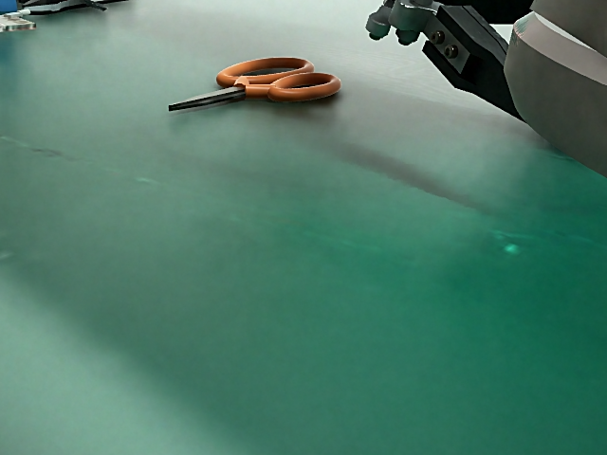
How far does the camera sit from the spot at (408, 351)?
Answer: around 0.166 meters
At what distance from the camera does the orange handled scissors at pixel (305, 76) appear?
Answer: around 0.390 meters
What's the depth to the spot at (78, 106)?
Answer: around 0.324 meters
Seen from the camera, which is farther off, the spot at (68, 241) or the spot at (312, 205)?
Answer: the spot at (312, 205)
